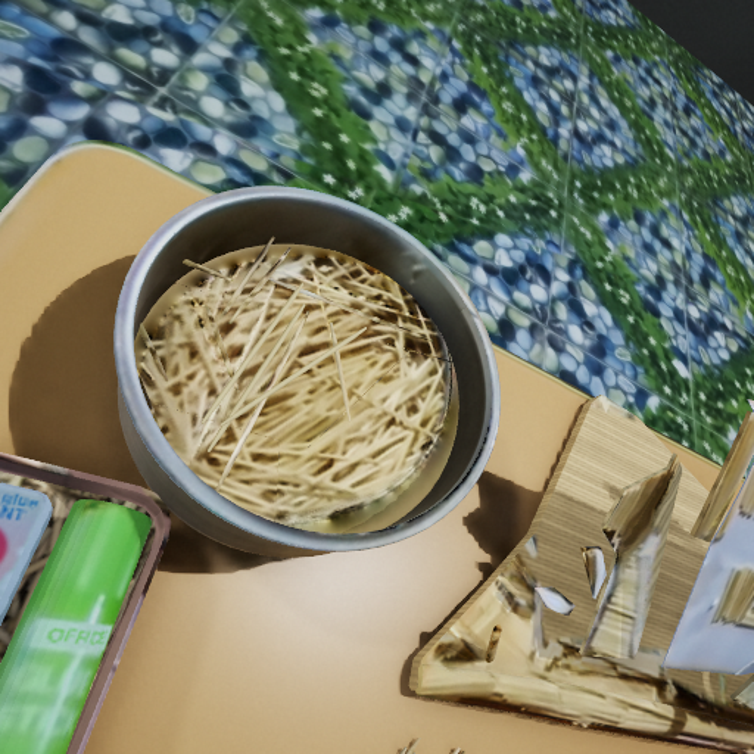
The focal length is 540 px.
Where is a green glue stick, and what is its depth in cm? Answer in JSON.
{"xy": [80, 570], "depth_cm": 11.9}
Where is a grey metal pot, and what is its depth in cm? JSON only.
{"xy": [162, 265], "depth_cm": 15.6}
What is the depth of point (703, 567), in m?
0.173
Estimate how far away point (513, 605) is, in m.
0.199
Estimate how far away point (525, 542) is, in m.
0.214
